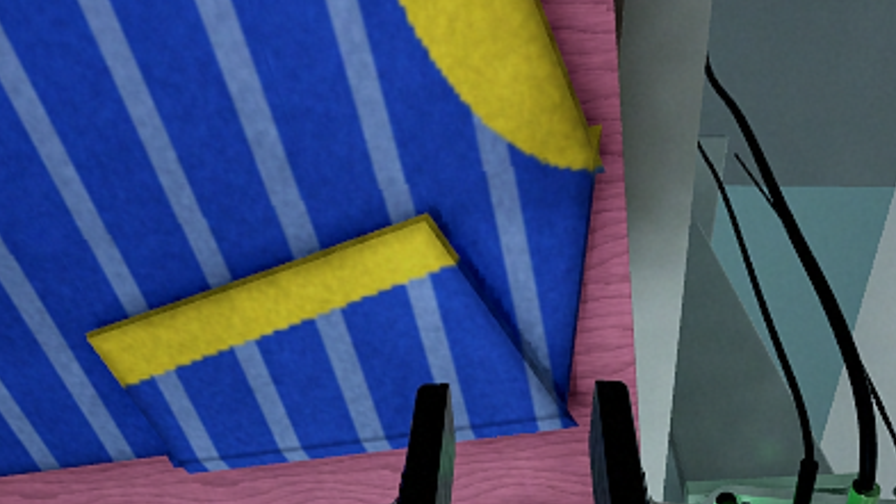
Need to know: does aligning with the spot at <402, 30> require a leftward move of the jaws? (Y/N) Y
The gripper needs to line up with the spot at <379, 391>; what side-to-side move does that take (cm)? 4.1 centimetres to the left
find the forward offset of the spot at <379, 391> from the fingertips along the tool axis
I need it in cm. 3.8 centimetres
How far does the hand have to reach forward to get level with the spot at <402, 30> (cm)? 6.1 centimetres
